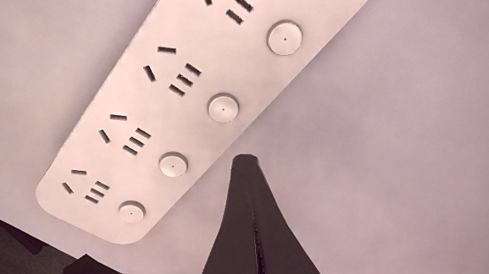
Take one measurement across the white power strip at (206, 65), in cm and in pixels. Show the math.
True span ~ 6.7 cm
Endpoints: (150, 12), (258, 114)
Span in pixels = sqrt((258 - 150)**2 + (114 - 12)**2) = 149 px
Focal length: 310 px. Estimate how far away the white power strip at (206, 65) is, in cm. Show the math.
Distance from the camera = focal length * true span / span in pixels = 310 * 6.7 / 149 = 13.9 cm
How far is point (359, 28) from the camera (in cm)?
15.9
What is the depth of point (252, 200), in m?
0.088
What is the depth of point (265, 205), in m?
0.086
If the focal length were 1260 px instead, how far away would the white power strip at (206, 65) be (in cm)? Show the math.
Distance from the camera = focal length * true span / span in pixels = 1260 * 6.7 / 149 = 56.7 cm
